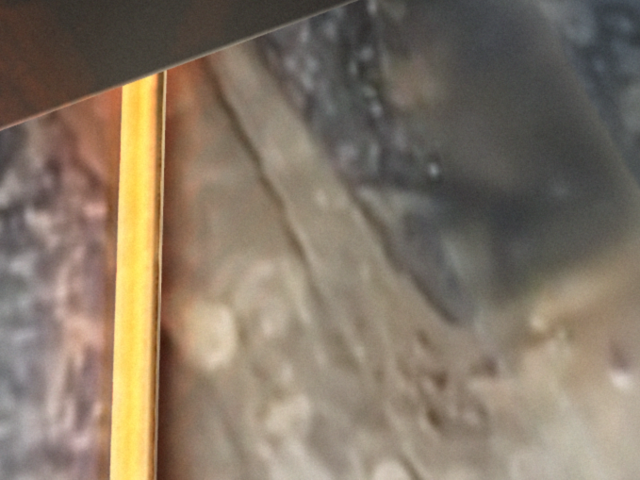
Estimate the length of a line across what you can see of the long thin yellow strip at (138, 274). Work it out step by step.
True size: about 1.3 cm
Edge pixels: (116, 274), (161, 275)
Apparent size = sqrt((161 - 116)^2 + (275 - 274)^2) = 45 px
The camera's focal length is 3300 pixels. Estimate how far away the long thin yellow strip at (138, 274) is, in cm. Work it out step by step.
Distance from the camera = focal length * true size / apparent size = 3300 * 1.3 / 45 = 95.3 cm
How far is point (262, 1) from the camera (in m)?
0.868
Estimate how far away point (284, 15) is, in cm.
88.0
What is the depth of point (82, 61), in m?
0.854
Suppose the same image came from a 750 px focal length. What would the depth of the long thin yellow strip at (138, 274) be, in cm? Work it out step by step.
Distance from the camera = focal length * true size / apparent size = 750 * 1.3 / 45 = 21.7 cm
